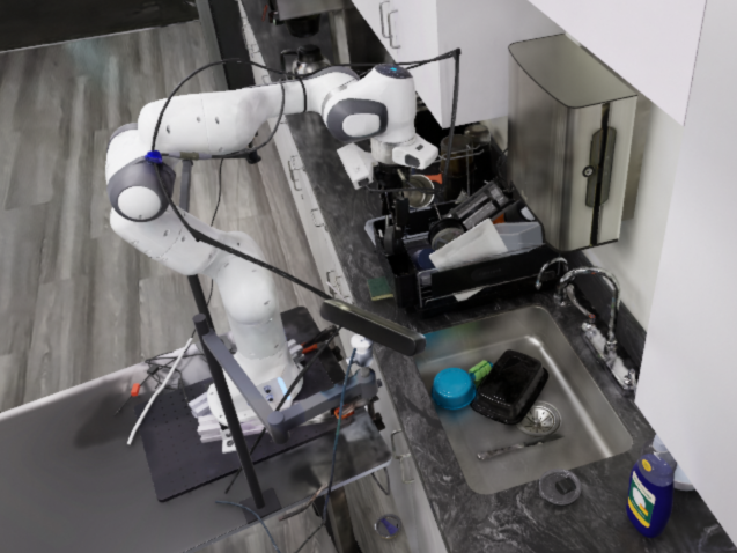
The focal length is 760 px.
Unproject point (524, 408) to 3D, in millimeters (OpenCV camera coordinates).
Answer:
(405, 343, 1951)

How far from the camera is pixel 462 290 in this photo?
2.02 metres

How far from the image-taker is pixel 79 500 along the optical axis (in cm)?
173.6

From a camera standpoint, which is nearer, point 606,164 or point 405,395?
point 606,164

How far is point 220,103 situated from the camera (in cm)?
134.8

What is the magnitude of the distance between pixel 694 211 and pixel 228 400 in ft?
2.98

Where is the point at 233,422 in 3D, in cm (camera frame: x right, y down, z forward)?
(-25.5, 27.8, 147.9)

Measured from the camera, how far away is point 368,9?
96.06 inches

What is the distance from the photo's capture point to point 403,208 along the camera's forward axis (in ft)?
4.97

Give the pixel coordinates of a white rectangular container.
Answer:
(472, 244)

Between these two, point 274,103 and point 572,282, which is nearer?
point 274,103

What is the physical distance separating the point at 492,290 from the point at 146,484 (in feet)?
3.26

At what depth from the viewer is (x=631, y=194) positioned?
166.9 cm

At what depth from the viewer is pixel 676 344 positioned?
1005 mm

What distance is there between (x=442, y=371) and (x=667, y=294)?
3.513 feet

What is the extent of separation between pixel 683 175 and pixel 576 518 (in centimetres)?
89.5

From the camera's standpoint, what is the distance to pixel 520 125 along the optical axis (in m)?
1.71

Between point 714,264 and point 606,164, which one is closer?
point 714,264
